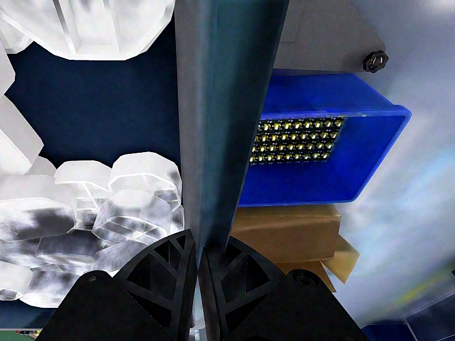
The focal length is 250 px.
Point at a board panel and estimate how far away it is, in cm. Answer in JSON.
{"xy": [293, 147], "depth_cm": 101.6}
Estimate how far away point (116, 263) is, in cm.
14.5
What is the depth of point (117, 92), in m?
0.115
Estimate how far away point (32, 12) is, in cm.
6.6
